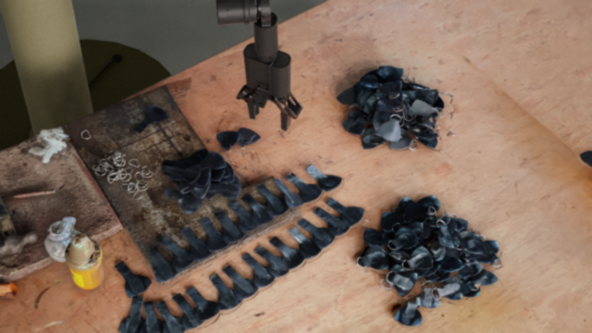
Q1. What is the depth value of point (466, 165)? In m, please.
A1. 2.42

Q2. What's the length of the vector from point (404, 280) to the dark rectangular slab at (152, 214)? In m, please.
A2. 0.52

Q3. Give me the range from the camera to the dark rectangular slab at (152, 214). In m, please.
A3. 2.32

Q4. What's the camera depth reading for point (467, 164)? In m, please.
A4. 2.42

